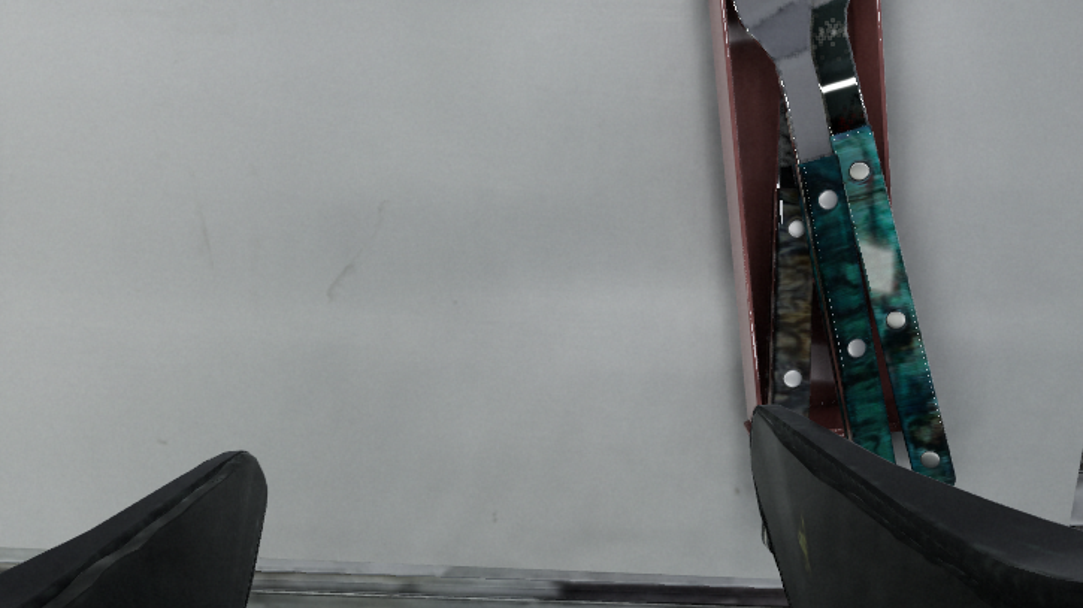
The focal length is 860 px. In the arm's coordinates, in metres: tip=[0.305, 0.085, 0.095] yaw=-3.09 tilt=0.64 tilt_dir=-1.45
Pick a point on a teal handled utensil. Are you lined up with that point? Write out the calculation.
Teal handled utensil: pixel (829, 238)
Spot straight below the gripper: (536, 271)
Error right in the image ≈ 0.089 m
Error up in the image ≈ 0.008 m
Image right, in the arm's axes = (cos(yaw), sin(yaw)) = (cos(-3.09), sin(-3.09)) = (-0.999, -0.052)
Image up, in the arm's axes = (-sin(yaw), cos(yaw)) = (0.052, -0.999)
Move = error right × image right + error up × image up = 0.089 × (-0.999, -0.052) + 0.008 × (0.052, -0.999) = (-0.088, -0.013) m
Goal = tip + move = (0.305, 0.085) + (-0.088, -0.013) = (0.217, 0.072) m
Length of the move = √((-0.088)² + (-0.013)²) = 0.089 m
Lined up (within 0.02 m)? 0.089 ≥ 0.02, so no
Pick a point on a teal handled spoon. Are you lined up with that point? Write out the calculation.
Teal handled spoon: pixel (855, 123)
Spot straight below the gripper: (536, 271)
Error right in the image ≈ 0.097 m
Error up in the image ≈ 0.041 m
Image right, in the arm's axes = (cos(yaw), sin(yaw)) = (cos(-3.09), sin(-3.09)) = (-0.999, -0.052)
Image up, in the arm's axes = (-sin(yaw), cos(yaw)) = (0.052, -0.999)
Move = error right × image right + error up × image up = 0.097 × (-0.999, -0.052) + 0.041 × (0.052, -0.999) = (-0.095, -0.046) m
Goal = tip + move = (0.305, 0.085) + (-0.095, -0.046) = (0.210, 0.039) m
Length of the move = √((-0.095)² + (-0.046)²) = 0.106 m
Lined up (within 0.02 m)? 0.106 ≥ 0.02, so no
